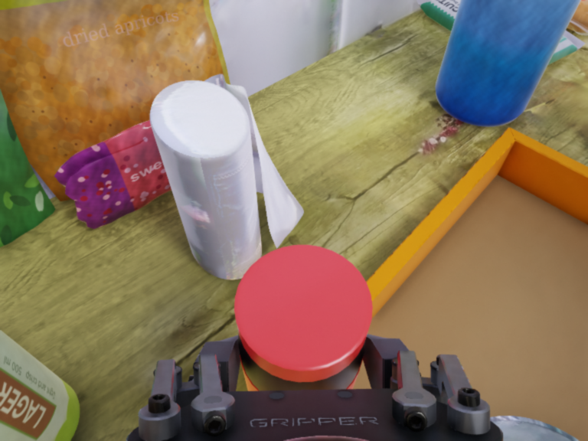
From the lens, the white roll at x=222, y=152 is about 0.289 metres away.
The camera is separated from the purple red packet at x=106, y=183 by 0.400 metres.
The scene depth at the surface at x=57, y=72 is 0.375 metres.
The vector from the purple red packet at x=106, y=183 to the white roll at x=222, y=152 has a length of 0.161 metres.
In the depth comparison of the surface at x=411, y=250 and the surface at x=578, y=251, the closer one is the surface at x=411, y=250.
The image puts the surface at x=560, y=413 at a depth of 0.343 metres.
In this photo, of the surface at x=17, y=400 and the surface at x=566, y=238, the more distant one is the surface at x=566, y=238.
